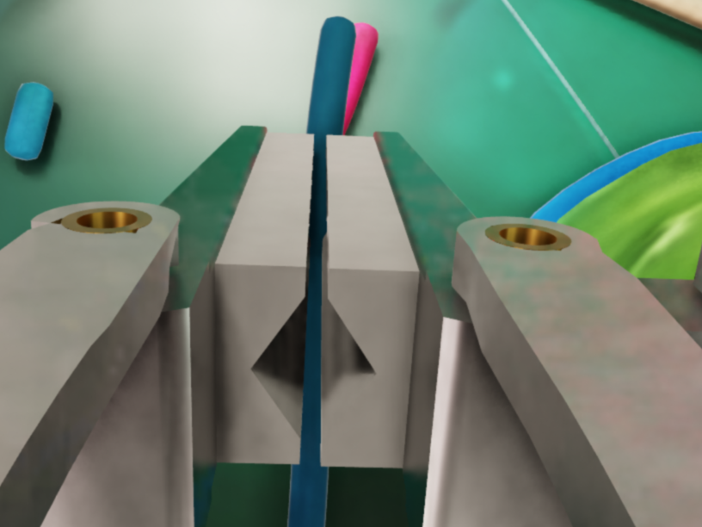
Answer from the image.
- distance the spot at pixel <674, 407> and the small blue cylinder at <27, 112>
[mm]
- 164 mm.
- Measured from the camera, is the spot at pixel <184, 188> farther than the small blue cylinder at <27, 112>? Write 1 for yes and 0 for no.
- 0
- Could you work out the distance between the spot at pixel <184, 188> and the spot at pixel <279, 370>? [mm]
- 23 mm.
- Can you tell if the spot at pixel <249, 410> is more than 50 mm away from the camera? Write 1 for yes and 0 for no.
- 1
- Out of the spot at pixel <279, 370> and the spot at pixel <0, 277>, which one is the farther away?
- The spot at pixel <279, 370>.
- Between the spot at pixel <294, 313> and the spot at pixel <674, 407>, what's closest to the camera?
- The spot at pixel <674, 407>.
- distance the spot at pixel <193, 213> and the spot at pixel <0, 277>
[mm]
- 32 mm.
